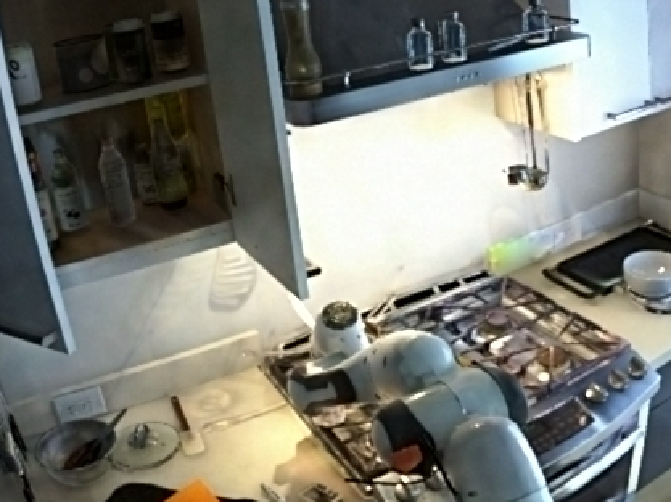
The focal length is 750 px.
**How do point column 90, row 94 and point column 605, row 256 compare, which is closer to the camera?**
point column 90, row 94

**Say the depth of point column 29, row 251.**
~1.12 m

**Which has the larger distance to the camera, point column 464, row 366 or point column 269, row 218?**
point column 269, row 218

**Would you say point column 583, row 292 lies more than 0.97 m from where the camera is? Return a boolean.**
true

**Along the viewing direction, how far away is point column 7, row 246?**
~1.14 m

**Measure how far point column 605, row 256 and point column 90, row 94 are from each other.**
~1.64 m

